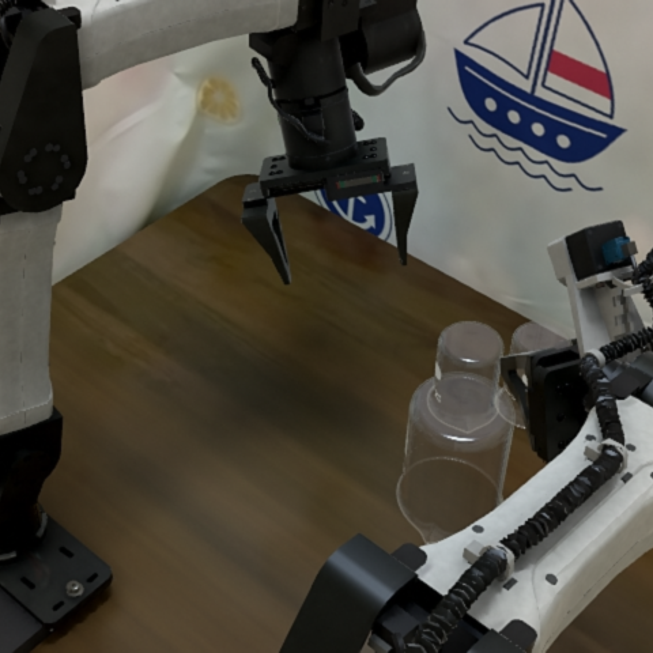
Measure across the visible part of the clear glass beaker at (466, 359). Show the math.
Actual size ≈ 8.9 cm
Edge pixels: (460, 431), (470, 321)
Size in the image = √((470 − 460)² + (431 − 321)²) = 110 px
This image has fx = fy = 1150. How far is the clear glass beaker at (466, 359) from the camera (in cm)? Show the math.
Depth = focal length × actual size / size in the image = 1150 × 8.9 / 110 = 93.0 cm
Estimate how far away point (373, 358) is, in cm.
115.6
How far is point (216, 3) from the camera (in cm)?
76.7
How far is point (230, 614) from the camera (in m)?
0.94
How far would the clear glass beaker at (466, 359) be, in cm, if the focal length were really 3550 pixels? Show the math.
Depth = focal length × actual size / size in the image = 3550 × 8.9 / 110 = 287.2 cm
